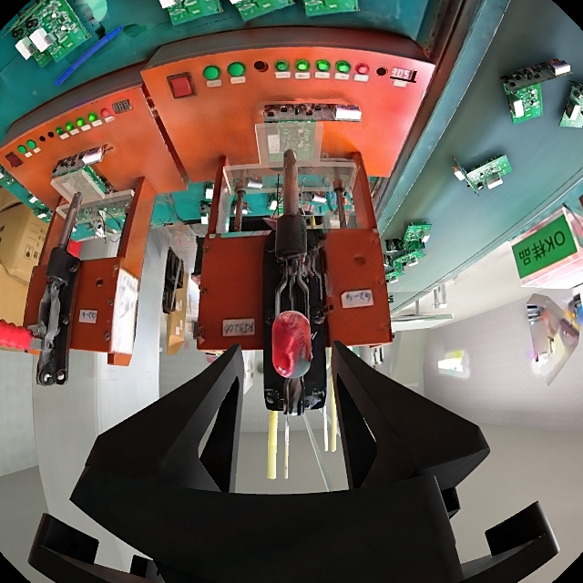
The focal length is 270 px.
Depth of the green circuit board at pixel (296, 110) from the viewer in m?
0.232 m.

Depth of pixel (504, 121) from the viewer in m?
0.249 m.

Depth of pixel (392, 257) from the viewer in m?
0.737 m.

Depth of pixel (190, 11) from the viewer in m?
0.157 m.

